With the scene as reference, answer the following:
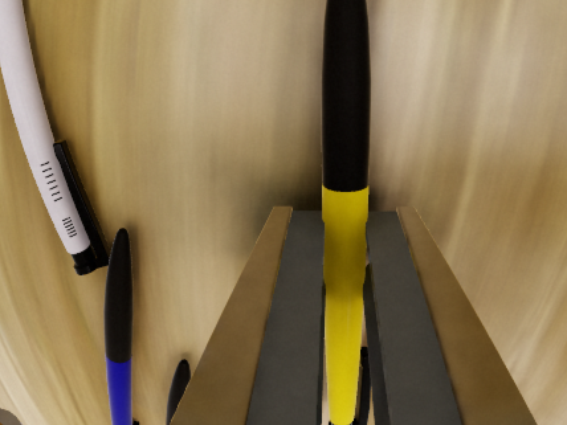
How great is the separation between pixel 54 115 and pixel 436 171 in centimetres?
10.4

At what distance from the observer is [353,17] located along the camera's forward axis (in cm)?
6.2

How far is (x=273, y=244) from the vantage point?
0.074 metres

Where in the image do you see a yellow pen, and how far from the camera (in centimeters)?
(337, 205), 7.8 centimeters

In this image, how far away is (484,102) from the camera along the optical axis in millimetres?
82

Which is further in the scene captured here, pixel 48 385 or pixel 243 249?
pixel 48 385

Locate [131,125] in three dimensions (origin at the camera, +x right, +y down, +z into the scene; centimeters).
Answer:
(-3.9, -2.1, 9.4)

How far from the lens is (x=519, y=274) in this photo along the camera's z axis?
10.2cm

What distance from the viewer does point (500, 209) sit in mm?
94

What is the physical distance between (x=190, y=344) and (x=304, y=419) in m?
0.094

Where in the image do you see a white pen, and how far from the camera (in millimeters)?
(56, 186), 96 millimeters

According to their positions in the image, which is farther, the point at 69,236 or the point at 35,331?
the point at 35,331

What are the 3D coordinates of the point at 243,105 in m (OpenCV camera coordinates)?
(-0.010, -0.025, 0.089)

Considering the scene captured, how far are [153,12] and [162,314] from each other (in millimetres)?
89

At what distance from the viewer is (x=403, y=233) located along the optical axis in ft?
0.250

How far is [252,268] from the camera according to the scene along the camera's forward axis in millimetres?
67

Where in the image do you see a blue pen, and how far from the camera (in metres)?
(117, 380), 0.126 metres

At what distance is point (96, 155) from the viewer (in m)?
0.099

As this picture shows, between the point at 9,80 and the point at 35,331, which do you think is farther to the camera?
the point at 35,331

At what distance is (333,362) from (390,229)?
0.043 metres
